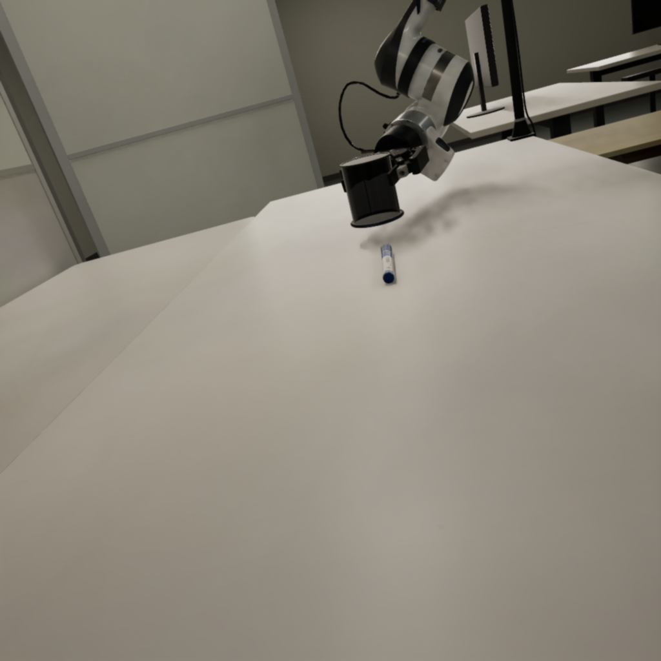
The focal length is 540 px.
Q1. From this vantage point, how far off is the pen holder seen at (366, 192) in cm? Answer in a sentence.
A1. I'd estimate 85.7 centimetres.

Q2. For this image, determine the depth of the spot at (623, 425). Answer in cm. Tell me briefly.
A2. Somewhere near 33.9 centimetres.

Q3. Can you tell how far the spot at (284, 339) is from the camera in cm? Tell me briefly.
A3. Depth: 62.3 centimetres.

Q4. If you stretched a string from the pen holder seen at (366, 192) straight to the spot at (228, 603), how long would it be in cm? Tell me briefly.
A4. Estimated: 68.1 centimetres.

